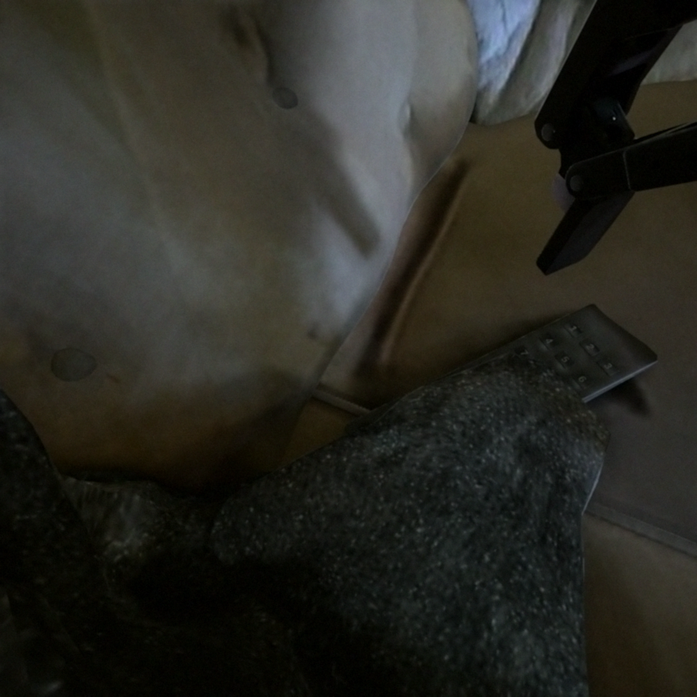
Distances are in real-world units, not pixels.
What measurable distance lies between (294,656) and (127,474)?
0.277 ft

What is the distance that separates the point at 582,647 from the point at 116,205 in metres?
0.21

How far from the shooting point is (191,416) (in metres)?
0.17

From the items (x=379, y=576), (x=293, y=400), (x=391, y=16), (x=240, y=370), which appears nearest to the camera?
(x=379, y=576)

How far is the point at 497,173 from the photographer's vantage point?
291mm

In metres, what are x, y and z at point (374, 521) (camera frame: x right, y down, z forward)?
(0.008, 0.053, 0.127)

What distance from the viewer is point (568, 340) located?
21.4cm

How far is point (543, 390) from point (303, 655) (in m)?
0.12

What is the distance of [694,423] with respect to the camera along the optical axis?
18.9 centimetres

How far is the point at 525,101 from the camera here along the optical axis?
0.31 m

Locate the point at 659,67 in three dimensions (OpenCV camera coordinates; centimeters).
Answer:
(21.8, -19.7, 28.9)

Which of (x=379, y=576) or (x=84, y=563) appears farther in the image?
(x=379, y=576)

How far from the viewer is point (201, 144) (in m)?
0.17

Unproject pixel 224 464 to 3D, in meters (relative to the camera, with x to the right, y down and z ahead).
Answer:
(-0.055, 0.051, 0.182)

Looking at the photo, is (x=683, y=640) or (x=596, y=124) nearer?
(x=596, y=124)

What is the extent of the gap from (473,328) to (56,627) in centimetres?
22.6

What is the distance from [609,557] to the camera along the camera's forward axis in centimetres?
16.9

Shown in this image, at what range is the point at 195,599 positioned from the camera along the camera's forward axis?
0.12 meters

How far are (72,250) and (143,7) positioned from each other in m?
0.09

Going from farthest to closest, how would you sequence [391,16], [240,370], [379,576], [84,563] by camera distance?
[391,16]
[240,370]
[379,576]
[84,563]

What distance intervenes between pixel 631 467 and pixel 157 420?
208mm

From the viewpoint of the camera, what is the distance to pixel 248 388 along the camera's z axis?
0.19 meters

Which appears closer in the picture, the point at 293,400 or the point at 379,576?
the point at 379,576
